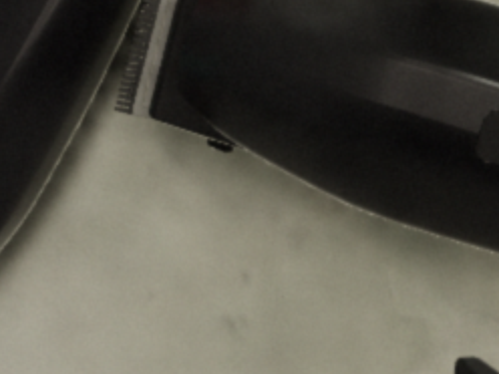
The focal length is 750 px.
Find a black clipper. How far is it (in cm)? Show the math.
Position in the image: (341, 63)
Endpoints: (419, 230), (484, 0)
Size in the image = sqrt((484 - 419)^2 + (230 - 0)^2) = 239 px
True size ≈ 4.8 cm
Distance from the camera = focal length * true size / size in the image = 750 * 4.8 / 239 = 15.1 cm
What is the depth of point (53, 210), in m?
0.217
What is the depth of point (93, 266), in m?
0.215
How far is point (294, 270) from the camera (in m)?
0.198
